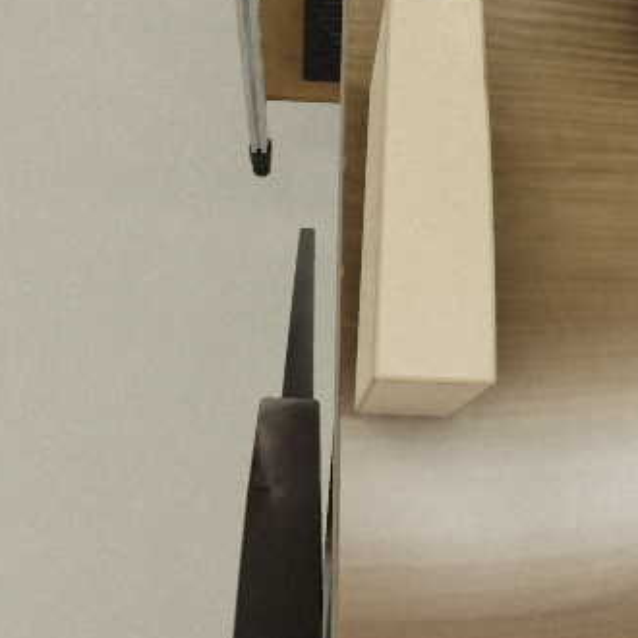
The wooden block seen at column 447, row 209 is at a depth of 8.8 centimetres.
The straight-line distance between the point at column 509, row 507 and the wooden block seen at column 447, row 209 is 5.0 centimetres.
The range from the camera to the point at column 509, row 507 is 10.6 centimetres.
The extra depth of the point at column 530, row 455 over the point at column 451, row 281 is 2.3 centimetres.
